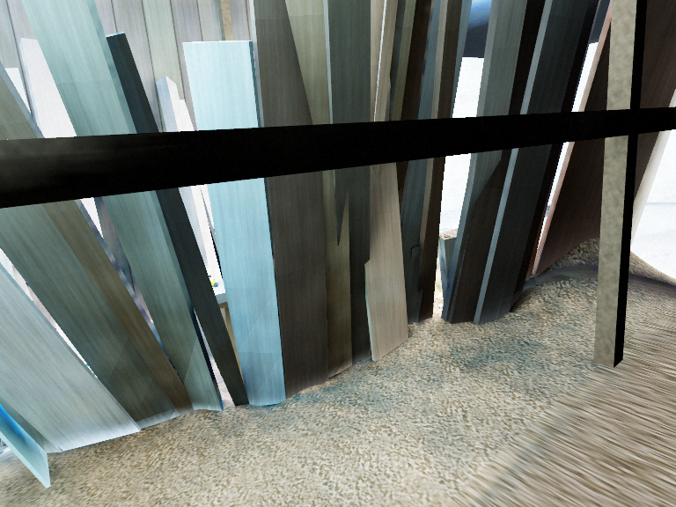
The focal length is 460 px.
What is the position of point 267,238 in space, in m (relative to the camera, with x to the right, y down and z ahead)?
(-0.254, -0.055, 1.646)

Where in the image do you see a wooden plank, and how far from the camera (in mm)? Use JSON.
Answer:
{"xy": [424, 25], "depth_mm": 1611}

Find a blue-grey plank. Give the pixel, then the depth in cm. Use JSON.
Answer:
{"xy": [445, 257], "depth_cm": 204.5}

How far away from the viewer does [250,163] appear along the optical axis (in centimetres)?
73.8

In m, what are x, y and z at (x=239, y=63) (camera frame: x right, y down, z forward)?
(-0.294, -0.568, 1.376)

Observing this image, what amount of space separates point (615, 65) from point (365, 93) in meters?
0.793

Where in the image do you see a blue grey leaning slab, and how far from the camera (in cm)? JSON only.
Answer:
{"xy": [255, 338], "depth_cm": 187.5}

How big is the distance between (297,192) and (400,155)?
748 millimetres

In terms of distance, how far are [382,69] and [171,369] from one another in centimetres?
137.0

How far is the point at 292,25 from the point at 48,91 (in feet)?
6.472

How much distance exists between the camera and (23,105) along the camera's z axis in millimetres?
1067

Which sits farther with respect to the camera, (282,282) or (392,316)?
(392,316)

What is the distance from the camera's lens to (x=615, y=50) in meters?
1.447

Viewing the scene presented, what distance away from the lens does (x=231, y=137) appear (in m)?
0.715

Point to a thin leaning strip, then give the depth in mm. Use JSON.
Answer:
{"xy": [189, 245], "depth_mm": 1529}

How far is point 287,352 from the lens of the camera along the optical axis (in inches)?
74.73

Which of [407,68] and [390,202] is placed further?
[390,202]

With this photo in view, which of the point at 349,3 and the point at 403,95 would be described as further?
the point at 403,95

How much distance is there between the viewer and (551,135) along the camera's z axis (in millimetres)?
1218

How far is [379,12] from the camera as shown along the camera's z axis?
1611mm

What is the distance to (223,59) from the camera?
137.5cm
